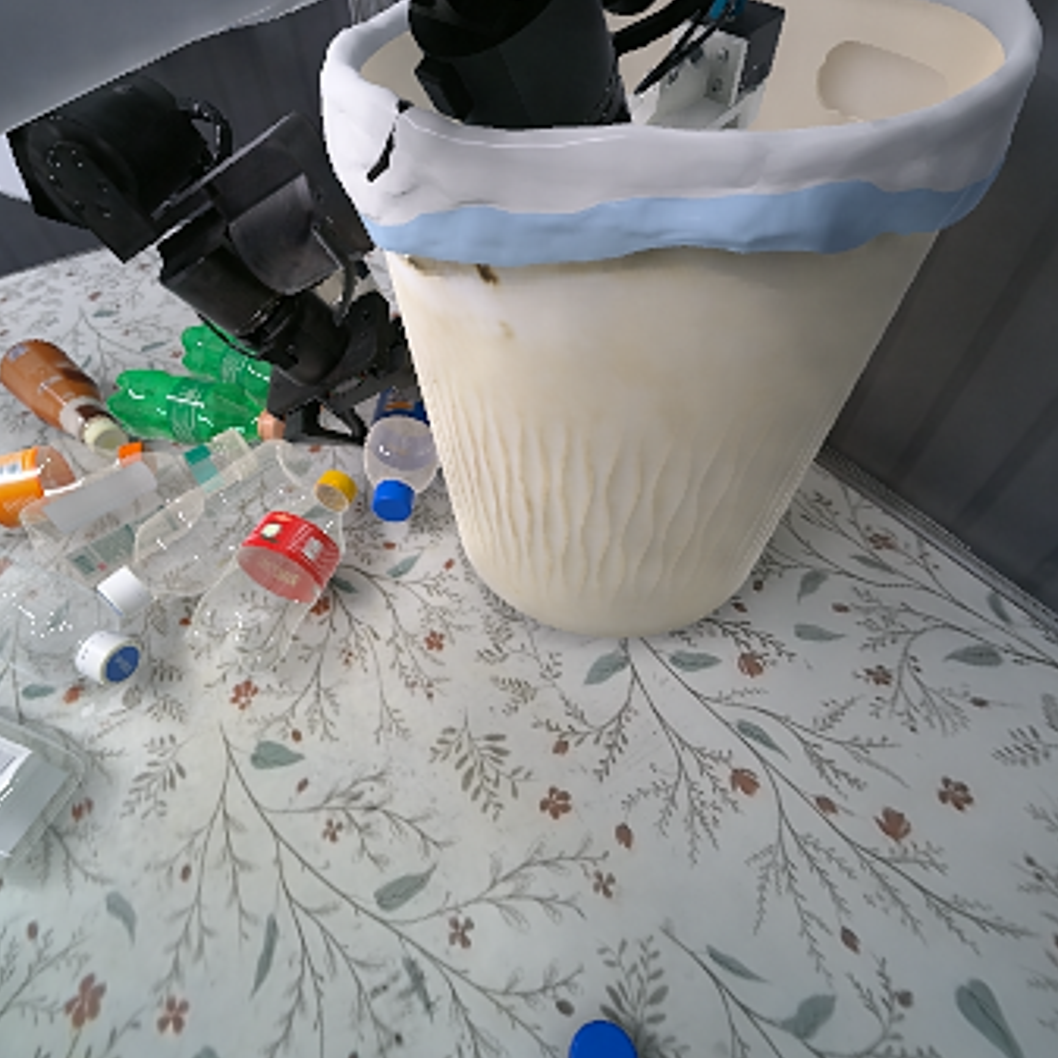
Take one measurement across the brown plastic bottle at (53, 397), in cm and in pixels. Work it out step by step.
Real size ~ 5.6 cm
Edge pixels: (35, 416), (81, 370)
Apparent size = sqrt((81 - 35)**2 + (416 - 370)**2) = 65 px
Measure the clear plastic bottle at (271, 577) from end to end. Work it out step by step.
Real size ~ 14.5 cm
Edge pixels: (219, 665), (328, 483)
Apparent size = sqrt((328 - 219)**2 + (665 - 483)**2) = 212 px
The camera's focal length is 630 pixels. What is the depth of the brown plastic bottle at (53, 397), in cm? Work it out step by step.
Distance from the camera = focal length * real size / apparent size = 630 * 5.6 / 65 = 54.3 cm
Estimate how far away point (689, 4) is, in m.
0.223
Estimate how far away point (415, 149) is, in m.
0.203
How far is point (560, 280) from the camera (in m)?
0.214
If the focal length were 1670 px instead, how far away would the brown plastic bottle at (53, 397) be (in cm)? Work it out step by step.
Distance from the camera = focal length * real size / apparent size = 1670 * 5.6 / 65 = 143.9 cm
